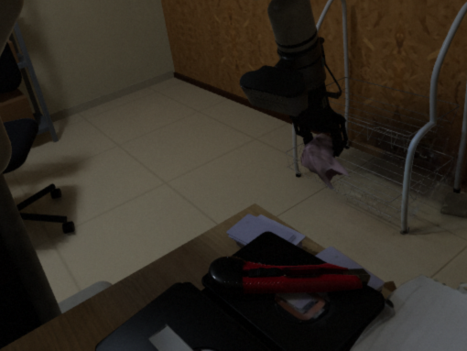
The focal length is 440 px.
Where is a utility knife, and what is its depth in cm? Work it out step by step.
Location: (246, 276)
Edges: (208, 273), (366, 284)
Span in the image = √((366 - 208)² + (284 - 273)²) = 158 px
True span ≈ 15.1 cm
Depth = focal length · true span / span in the image = 440 · 15.1 / 158 = 42.1 cm
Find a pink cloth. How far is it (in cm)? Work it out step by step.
Location: (312, 151)
Edges: (307, 143), (339, 175)
Span in the image = √((339 - 307)² + (175 - 143)²) = 45 px
True span ≈ 7.6 cm
Depth = focal length · true span / span in the image = 440 · 7.6 / 45 = 74.3 cm
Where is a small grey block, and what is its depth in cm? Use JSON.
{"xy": [461, 205], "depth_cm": 174.2}
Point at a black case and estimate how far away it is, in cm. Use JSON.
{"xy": [347, 317], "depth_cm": 39.3}
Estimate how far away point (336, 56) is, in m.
2.16
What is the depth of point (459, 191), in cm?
182.4
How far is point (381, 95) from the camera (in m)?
2.03
